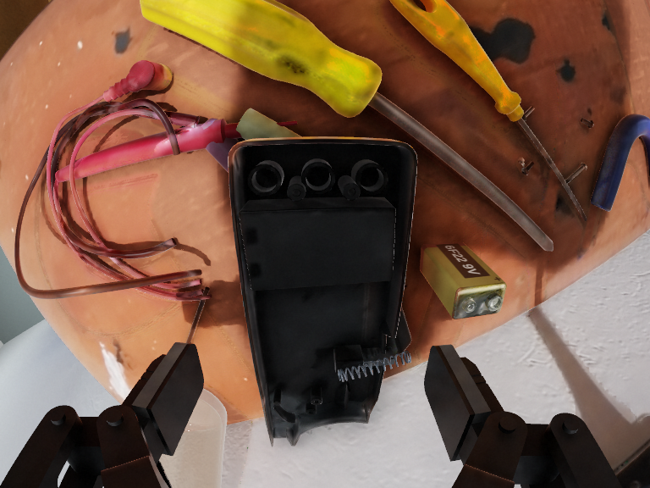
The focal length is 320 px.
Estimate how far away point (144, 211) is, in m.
0.142
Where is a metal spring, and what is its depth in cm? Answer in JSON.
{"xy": [340, 372], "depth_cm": 14.5}
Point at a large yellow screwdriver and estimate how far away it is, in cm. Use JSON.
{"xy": [283, 40], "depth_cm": 9.3}
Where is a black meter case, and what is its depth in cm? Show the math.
Location: (318, 307)
Endpoints: (241, 293), (404, 286)
Size in the image = √((404 - 241)² + (293 - 286)²) = 163 px
Real size ≈ 6.9 cm
Distance from the camera = focal length × real size / size in the image = 320 × 6.9 / 163 = 13.5 cm
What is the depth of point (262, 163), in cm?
11.2
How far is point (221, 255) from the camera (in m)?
0.154
